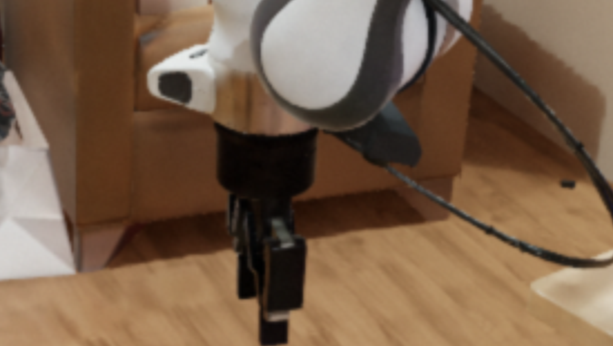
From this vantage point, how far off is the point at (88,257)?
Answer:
Looks like 266 cm.
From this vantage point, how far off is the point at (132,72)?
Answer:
Looks like 253 cm.
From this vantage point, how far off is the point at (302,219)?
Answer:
Looks like 291 cm.
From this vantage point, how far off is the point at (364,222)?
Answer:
Looks like 292 cm.
